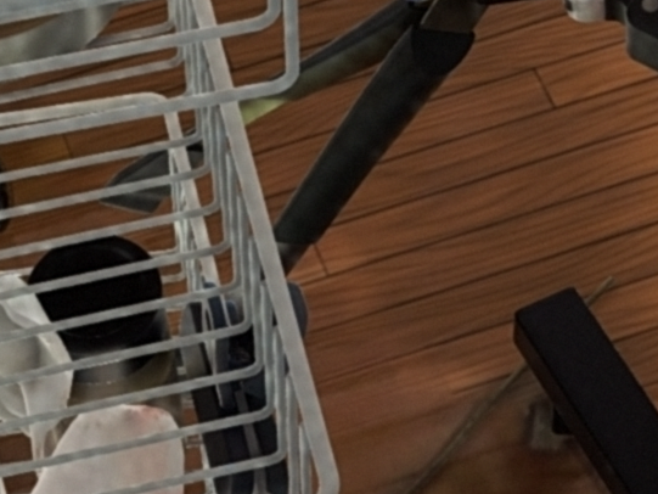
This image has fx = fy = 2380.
distance from the surface at (221, 326) to the surface at (51, 61)? (in m) 0.309 metres.
distance from the surface at (443, 100) to the surface at (203, 54)? (in m) 1.913 metres.
distance from the surface at (539, 190) to the surface at (91, 292)? (in m) 1.734 metres.
I need to know: is the surface at (613, 436) over 5 metres from the camera? No.
How much distance separates the camera from the surface at (51, 61)? (in m) 0.432 metres.
Looking at this photo, what's the depth of the surface at (221, 326)? (in m) 0.735 metres.
depth of the surface at (91, 292)
(in m) 0.740 metres.
Which lies at the greater depth: the surface at (443, 100) or the surface at (203, 54)? The surface at (443, 100).
